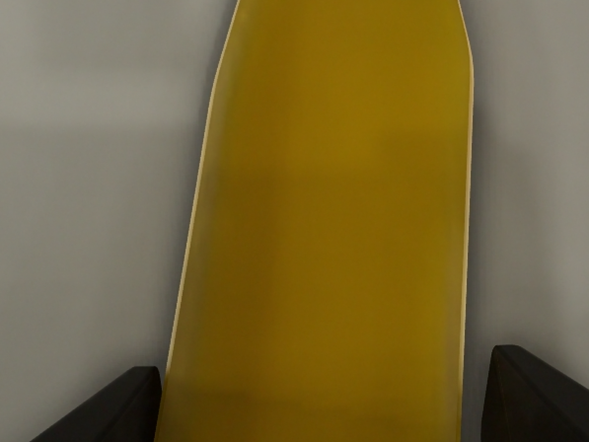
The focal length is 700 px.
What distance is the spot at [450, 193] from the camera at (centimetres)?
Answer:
8.0 centimetres.
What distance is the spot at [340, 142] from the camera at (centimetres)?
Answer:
8.2 centimetres.
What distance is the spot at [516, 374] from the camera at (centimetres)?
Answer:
6.8 centimetres.
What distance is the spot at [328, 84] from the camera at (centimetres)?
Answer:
8.5 centimetres.
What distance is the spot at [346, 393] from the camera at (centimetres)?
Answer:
7.3 centimetres.
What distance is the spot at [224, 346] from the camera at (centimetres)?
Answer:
7.5 centimetres.
